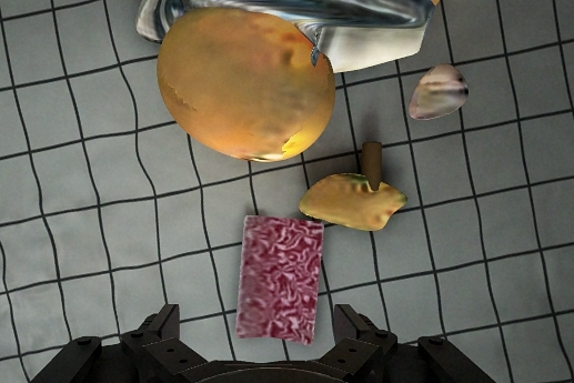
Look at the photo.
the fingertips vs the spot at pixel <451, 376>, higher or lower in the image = higher
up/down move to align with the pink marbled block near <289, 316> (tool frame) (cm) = down by 2.1
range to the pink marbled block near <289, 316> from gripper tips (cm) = 7.0
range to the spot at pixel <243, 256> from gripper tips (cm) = 6.4
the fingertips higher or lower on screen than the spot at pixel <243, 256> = lower
